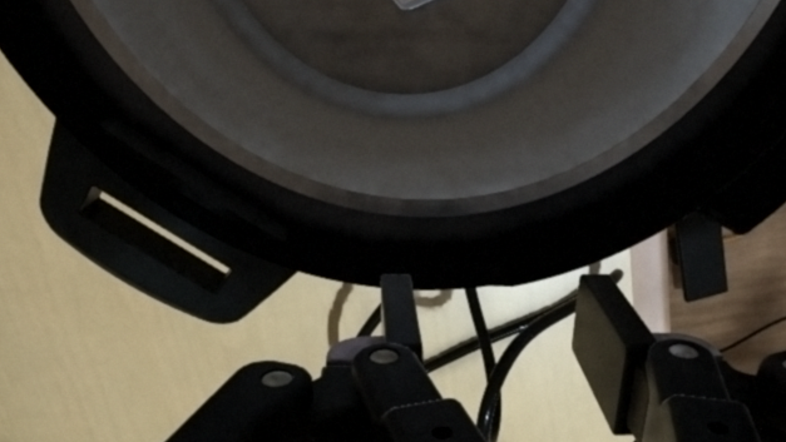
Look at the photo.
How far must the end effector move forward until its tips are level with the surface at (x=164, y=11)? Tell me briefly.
Approx. 0.115 metres.
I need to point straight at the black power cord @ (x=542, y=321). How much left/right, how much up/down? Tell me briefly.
Jog 0.054 metres to the right and 0.085 metres down.
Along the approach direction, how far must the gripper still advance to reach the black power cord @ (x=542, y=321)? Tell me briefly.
About 0.161 metres along the axis.
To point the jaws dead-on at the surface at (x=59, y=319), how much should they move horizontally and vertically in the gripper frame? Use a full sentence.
The gripper should go 0.242 metres to the left and 0.134 metres down.
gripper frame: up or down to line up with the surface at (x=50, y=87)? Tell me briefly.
It's up in the gripper's frame.
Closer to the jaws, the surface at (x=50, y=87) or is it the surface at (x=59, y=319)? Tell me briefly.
The nearer one: the surface at (x=50, y=87).
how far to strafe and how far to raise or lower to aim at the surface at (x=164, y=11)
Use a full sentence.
The move is 0.100 metres to the left and 0.063 metres up.
